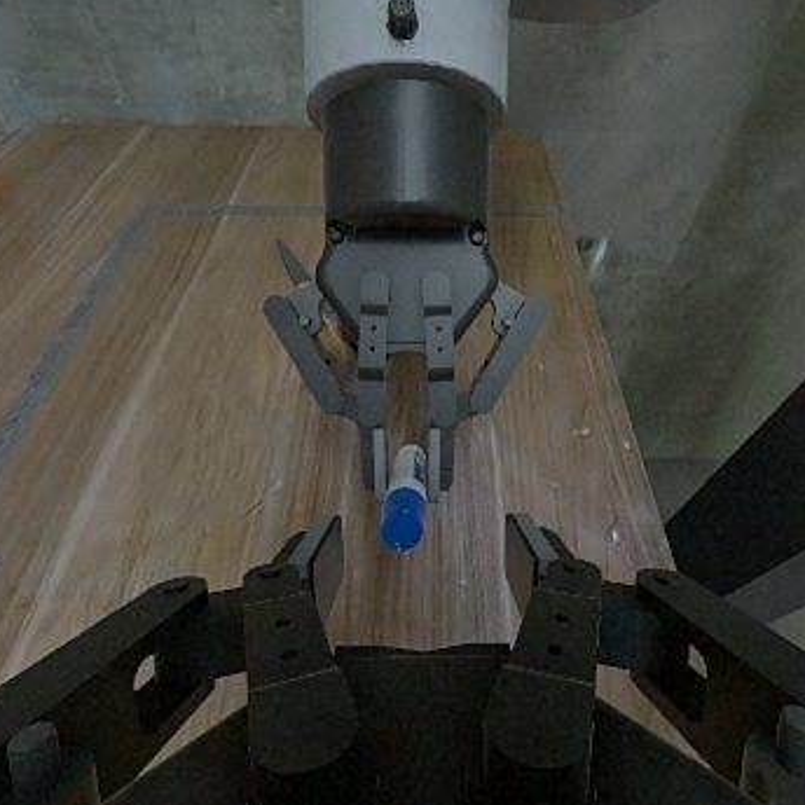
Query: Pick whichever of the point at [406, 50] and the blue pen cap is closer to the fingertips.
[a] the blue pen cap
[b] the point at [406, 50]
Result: [a] the blue pen cap
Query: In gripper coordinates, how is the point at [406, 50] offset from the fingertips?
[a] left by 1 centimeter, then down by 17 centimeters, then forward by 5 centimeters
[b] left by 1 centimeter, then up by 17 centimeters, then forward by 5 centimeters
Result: [b] left by 1 centimeter, then up by 17 centimeters, then forward by 5 centimeters
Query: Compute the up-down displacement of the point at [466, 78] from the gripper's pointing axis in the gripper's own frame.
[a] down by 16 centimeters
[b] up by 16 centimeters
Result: [b] up by 16 centimeters
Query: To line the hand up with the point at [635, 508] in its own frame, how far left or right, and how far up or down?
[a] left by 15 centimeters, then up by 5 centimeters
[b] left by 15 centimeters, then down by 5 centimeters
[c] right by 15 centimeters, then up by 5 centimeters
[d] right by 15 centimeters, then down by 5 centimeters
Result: [d] right by 15 centimeters, then down by 5 centimeters
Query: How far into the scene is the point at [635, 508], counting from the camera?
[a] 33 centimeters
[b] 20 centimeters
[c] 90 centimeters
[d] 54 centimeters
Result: [a] 33 centimeters
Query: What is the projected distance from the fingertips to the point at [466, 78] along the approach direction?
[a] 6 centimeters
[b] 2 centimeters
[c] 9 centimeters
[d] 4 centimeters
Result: [a] 6 centimeters
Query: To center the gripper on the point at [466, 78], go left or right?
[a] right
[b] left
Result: [a] right
